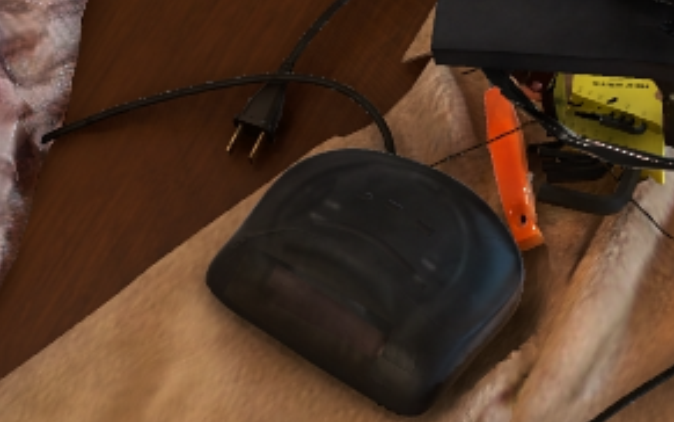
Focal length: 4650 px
camera-to-spot at pixel (515, 22) distance: 2.12 m
the spot at pixel (459, 328) depth value: 2.20 m
range the black power cord seen at (267, 96) to the spot at pixel (619, 49): 0.28 m
true distance the spot at pixel (580, 177) to the spot at pixel (459, 328): 0.11 m
the spot at pixel (211, 367) range from camera: 2.24 m
